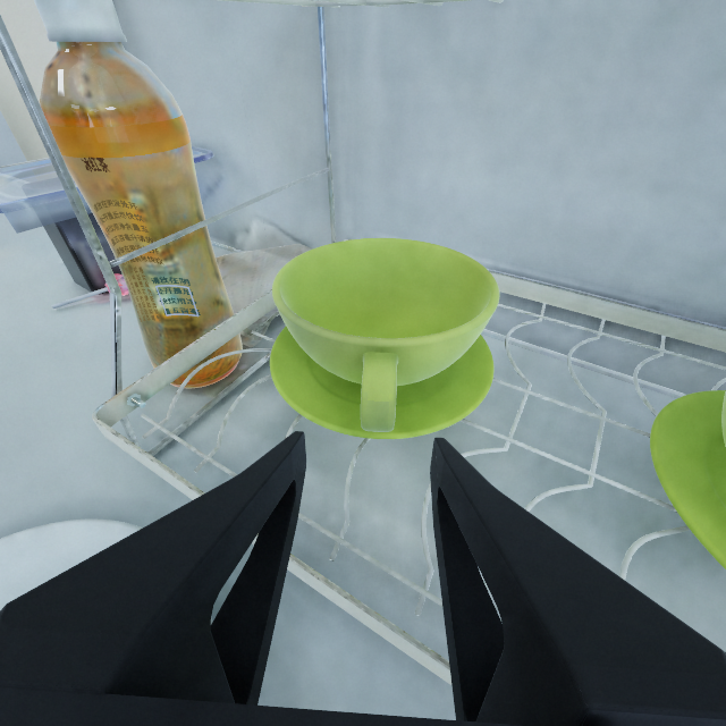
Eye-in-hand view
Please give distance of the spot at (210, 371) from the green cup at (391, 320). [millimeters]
135 mm
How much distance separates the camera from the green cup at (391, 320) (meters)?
0.231 m
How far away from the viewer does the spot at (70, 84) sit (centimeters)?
16.3 cm
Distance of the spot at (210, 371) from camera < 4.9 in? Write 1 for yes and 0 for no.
0
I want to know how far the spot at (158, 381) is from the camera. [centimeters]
21.1 cm
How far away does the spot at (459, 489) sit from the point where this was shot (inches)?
3.2 in
